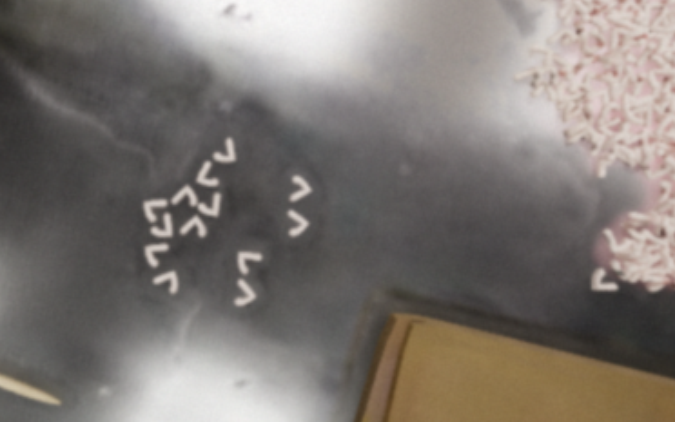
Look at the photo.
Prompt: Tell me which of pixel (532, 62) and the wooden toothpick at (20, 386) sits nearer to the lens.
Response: wooden toothpick at (20, 386)

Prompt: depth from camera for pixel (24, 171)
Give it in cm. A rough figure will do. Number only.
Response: 12

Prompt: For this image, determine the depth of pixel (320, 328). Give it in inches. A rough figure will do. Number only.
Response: 6

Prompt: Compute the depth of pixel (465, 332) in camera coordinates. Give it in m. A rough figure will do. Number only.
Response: 0.15

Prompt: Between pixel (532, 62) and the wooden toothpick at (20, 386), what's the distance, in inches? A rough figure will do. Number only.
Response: 8

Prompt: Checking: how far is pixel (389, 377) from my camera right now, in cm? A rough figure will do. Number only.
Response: 15

